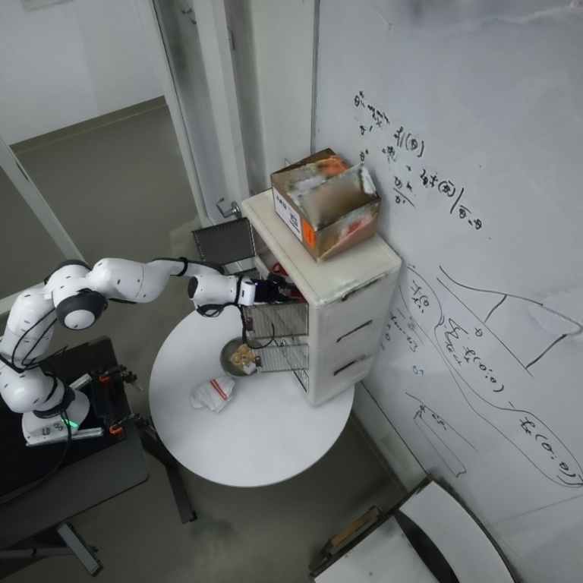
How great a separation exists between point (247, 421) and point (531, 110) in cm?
152.3

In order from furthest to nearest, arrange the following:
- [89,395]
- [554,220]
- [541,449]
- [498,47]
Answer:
[89,395]
[541,449]
[554,220]
[498,47]

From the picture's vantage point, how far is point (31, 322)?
1.115 m

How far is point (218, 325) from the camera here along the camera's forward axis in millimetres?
2113

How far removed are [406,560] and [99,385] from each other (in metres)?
1.483

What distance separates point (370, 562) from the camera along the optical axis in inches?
73.15

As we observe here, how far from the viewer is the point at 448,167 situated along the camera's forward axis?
0.962m

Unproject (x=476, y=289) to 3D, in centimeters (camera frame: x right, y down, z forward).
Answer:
(44.7, -0.5, 105.9)

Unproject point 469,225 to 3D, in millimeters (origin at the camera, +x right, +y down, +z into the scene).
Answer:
(399, -147, 983)

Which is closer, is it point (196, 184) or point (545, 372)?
point (545, 372)

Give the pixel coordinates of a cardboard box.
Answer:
(323, 187)

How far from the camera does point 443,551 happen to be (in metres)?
1.784

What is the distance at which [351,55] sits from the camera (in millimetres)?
1090

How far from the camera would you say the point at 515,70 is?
2.379 feet

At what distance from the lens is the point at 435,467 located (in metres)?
1.771

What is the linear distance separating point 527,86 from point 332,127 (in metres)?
0.678

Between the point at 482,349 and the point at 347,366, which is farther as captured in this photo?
the point at 347,366

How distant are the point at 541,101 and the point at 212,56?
118.8 cm

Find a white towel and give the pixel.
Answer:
(223, 392)
